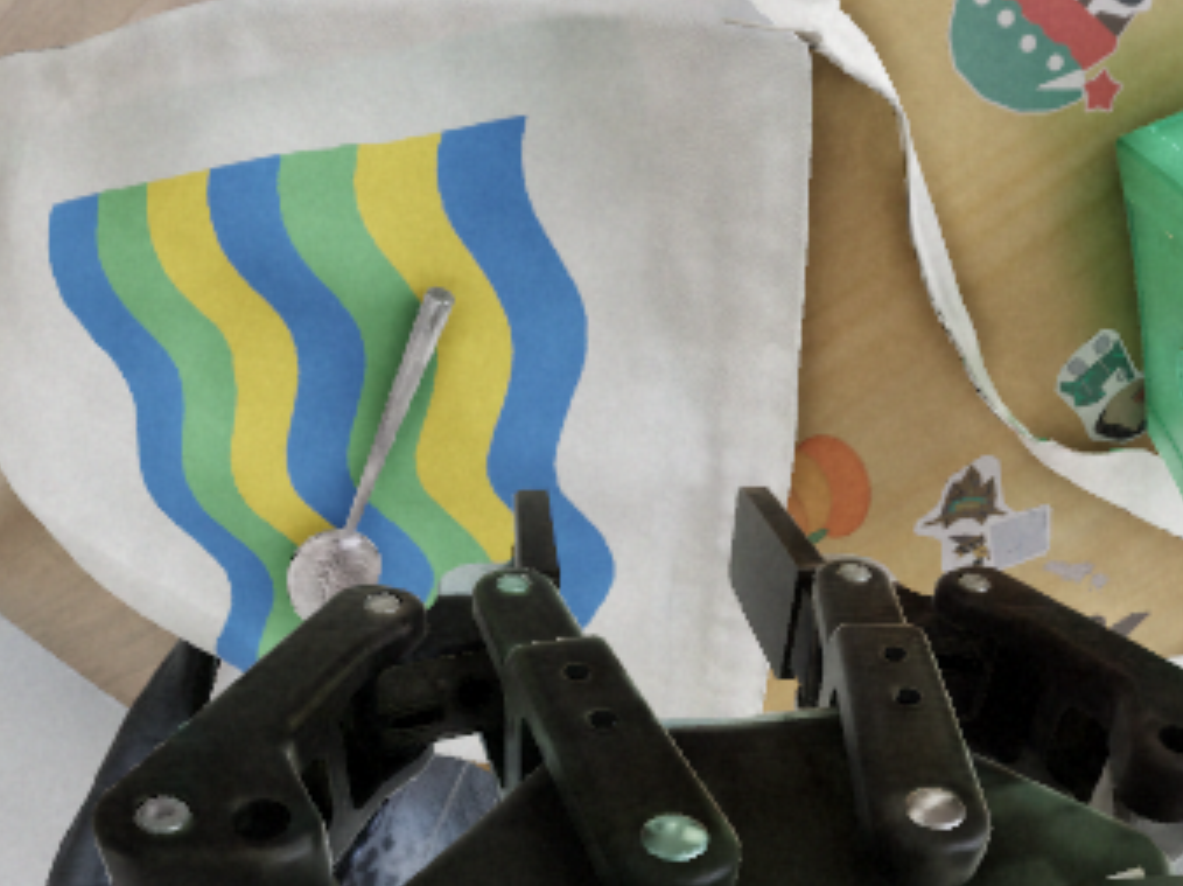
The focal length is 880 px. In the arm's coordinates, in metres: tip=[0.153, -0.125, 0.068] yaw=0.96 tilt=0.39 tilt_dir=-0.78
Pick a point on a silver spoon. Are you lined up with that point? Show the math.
Silver spoon: at (344, 565)
Where the gripper would land: (623, 286)
Offset right in the image ≈ -0.096 m
Offset up in the image ≈ -0.126 m
Image right, in the arm's axes = (cos(yaw), sin(yaw)) = (cos(0.96), sin(0.96)) = (0.574, 0.819)
Image up, in the arm's axes = (-sin(yaw), cos(yaw)) = (-0.819, 0.574)
Move = offset right × image right + offset up × image up = -0.096 × (0.574, 0.819) + (-0.126) × (-0.819, 0.574) = (0.048, -0.151) m
New position = tip + move = (0.153, -0.125) + (0.048, -0.151) = (0.201, -0.276) m
Distance to move = √(0.048² + (-0.151)²) = 0.158 m
Lined up (within 0.02 m)? 0.158 ≥ 0.02, so no
